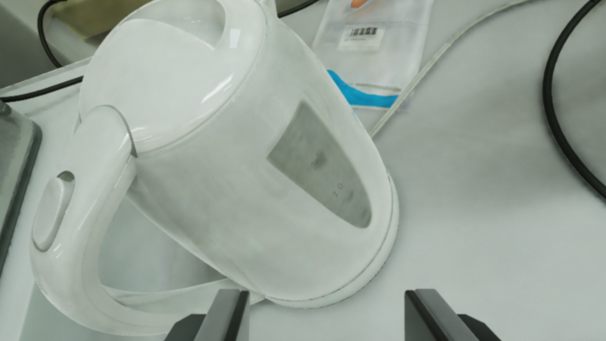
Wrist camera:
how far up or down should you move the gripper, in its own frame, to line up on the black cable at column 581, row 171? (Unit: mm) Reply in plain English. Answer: For the arm to point straight at the black cable at column 581, row 171, its up/down shift in gripper coordinates is 26 millimeters up.
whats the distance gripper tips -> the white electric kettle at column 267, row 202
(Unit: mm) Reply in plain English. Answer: From the end effector fingertips to the white electric kettle at column 267, row 202 it is 118 millimeters.
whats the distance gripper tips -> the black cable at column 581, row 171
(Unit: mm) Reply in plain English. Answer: From the end effector fingertips to the black cable at column 581, row 171 it is 311 millimeters.
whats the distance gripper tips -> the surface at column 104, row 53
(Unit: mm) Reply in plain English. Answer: From the end effector fingertips to the surface at column 104, row 53 it is 176 millimeters.
